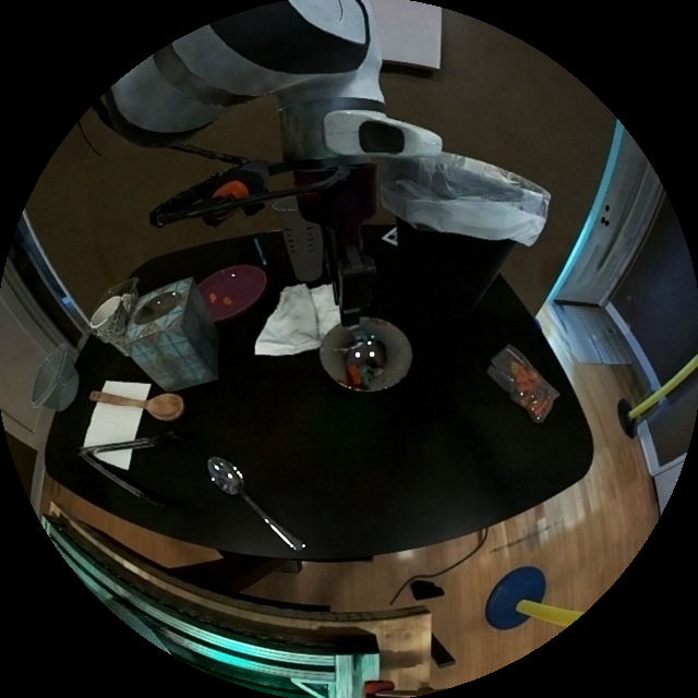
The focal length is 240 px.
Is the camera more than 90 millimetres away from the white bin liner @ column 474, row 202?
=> yes
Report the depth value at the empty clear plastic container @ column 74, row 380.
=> 313 millimetres
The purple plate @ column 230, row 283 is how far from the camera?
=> 514 millimetres
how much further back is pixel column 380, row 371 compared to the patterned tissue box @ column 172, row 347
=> 90 millimetres
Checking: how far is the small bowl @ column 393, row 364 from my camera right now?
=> 355 millimetres
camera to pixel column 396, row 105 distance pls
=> 405 millimetres
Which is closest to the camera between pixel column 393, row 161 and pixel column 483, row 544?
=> pixel column 393, row 161
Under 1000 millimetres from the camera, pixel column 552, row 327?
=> no
